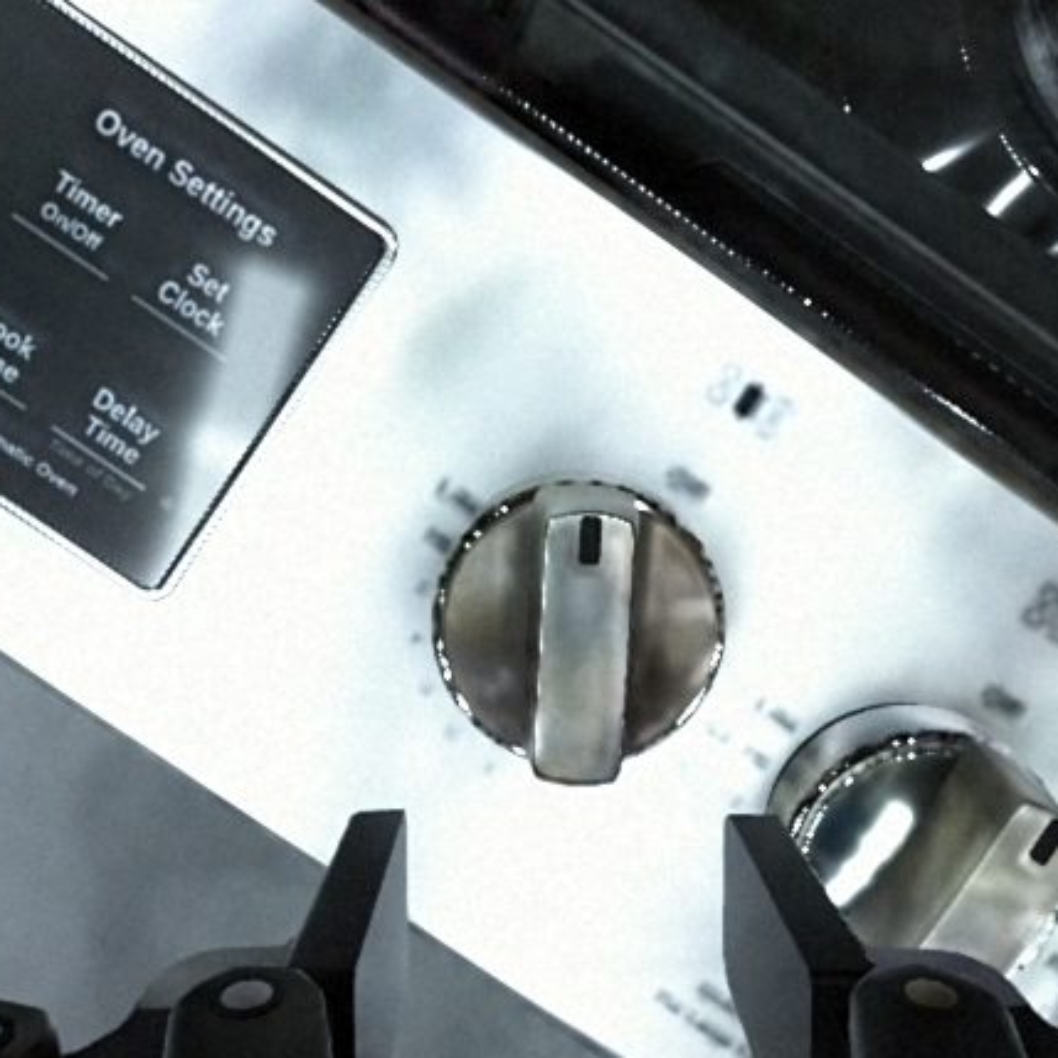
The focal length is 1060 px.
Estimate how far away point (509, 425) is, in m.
0.189
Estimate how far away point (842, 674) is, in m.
0.192
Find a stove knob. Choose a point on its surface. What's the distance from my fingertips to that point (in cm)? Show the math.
Where the fingertips would meet: pixel (566, 886), depth ≈ 12.9 cm
Stove knob: pixel (538, 617), depth ≈ 15.5 cm
Ahead = object depth − fingertip depth = 15.5 − 12.9 = 2.6 cm
Right of the fingertips ≈ -0.3 cm
Down from the fingertips ≈ -2.9 cm
Straight-line distance = √(ahead² + right² + down²) = √(2.6² + (-0.3)² + (-2.9)²) = 3.9 cm
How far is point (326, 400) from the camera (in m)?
0.189
